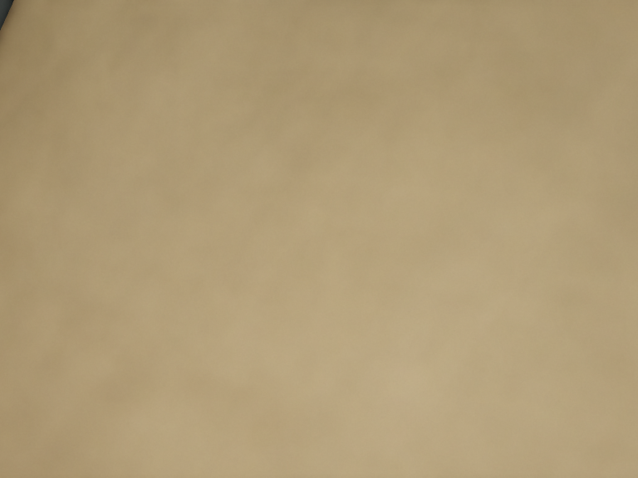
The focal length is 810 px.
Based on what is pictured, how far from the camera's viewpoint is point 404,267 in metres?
0.153

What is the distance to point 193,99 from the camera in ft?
0.554

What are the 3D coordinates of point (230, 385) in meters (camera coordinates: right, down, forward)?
(-0.017, 0.028, 0.154)

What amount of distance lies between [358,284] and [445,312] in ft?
0.056

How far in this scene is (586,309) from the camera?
0.147 metres

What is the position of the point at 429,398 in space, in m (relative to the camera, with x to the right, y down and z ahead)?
(0.020, 0.029, 0.147)

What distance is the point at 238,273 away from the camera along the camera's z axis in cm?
15.8

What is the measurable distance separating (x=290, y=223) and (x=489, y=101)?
0.150 feet

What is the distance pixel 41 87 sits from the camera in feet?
0.575

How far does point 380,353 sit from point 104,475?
0.057m

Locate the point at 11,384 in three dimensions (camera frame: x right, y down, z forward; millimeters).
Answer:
(-61, 29, 161)

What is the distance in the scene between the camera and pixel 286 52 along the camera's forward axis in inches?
6.61

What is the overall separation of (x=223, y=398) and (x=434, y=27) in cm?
8.5

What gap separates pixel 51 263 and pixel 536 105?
102mm

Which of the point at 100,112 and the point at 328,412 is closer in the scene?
the point at 328,412

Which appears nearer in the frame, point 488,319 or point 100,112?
point 488,319

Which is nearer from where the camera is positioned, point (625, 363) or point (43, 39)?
point (625, 363)

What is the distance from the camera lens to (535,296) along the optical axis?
0.148 meters

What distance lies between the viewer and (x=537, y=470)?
0.142 meters

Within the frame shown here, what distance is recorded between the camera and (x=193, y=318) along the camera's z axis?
0.518 ft

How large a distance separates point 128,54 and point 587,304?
0.107 meters
